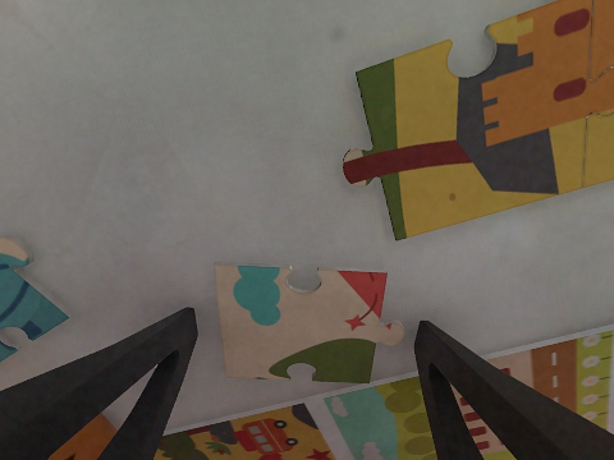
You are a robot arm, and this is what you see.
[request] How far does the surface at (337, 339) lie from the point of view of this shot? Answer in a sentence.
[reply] The camera is separated from the surface at (337, 339) by 111 mm.
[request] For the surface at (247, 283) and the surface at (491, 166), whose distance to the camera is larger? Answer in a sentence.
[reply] Comparing the surface at (247, 283) with the surface at (491, 166), the object at greater depth is the surface at (247, 283).
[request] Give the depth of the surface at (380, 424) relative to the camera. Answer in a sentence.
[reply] From the lens, the surface at (380, 424) is about 132 mm away.
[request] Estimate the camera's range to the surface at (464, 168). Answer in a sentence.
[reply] The surface at (464, 168) lies at roughly 83 mm from the camera.
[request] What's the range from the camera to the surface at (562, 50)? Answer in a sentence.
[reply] From the lens, the surface at (562, 50) is about 70 mm away.
